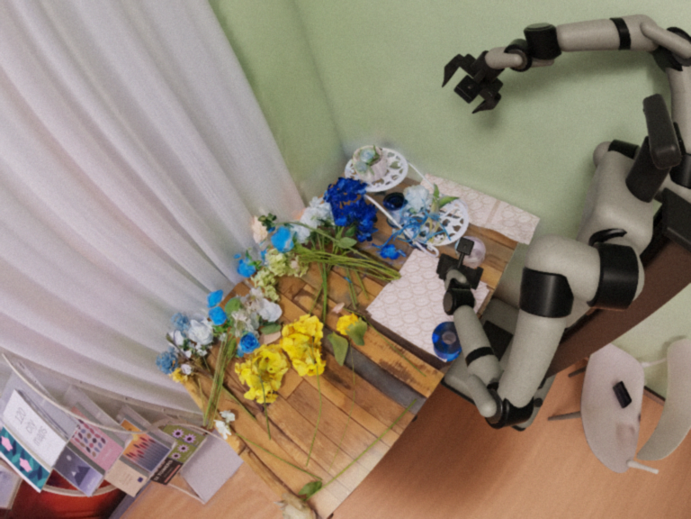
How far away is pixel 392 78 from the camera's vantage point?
2.757 ft

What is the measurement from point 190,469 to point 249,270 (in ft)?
4.496

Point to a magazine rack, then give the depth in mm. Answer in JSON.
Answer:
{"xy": [219, 454], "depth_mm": 1365}

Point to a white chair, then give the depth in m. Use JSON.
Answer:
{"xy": [600, 432], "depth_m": 0.718}

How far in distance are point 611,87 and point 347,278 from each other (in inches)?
36.51

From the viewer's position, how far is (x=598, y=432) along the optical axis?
0.721 m

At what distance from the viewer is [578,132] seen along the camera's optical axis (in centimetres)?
55.8

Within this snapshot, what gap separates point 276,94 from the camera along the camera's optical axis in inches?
36.58

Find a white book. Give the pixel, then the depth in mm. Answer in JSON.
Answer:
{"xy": [58, 441], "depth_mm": 504}

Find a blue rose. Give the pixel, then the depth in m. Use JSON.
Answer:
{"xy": [250, 347], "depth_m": 0.876}

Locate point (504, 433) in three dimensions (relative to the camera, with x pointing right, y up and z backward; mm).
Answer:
(753, -826, -1131)

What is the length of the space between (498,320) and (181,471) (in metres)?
1.969

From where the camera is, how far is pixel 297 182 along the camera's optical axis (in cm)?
121.7

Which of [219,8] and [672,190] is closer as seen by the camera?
[672,190]

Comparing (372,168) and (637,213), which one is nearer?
(637,213)

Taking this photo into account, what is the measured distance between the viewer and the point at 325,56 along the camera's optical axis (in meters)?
0.921

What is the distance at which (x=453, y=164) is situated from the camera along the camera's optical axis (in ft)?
3.201

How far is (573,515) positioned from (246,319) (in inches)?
69.16

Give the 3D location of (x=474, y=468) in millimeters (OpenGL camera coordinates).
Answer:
(600, -971, -1081)

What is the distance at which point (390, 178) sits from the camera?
95.4 cm

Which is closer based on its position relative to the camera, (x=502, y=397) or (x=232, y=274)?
(x=502, y=397)
